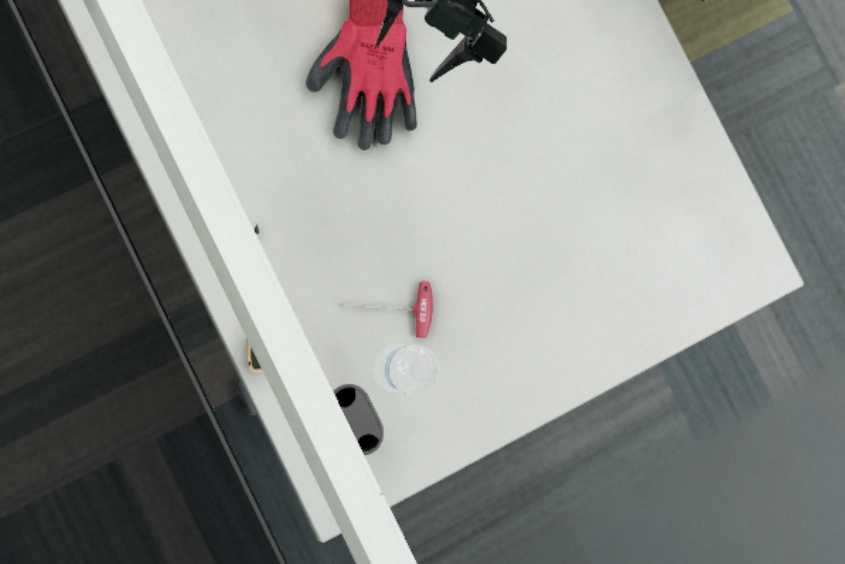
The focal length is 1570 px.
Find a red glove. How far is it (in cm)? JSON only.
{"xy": [361, 75], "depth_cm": 220.1}
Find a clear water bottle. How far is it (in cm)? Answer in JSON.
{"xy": [402, 354], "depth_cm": 200.8}
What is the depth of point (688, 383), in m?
3.02
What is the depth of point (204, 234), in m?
1.78
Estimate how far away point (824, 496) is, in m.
3.03
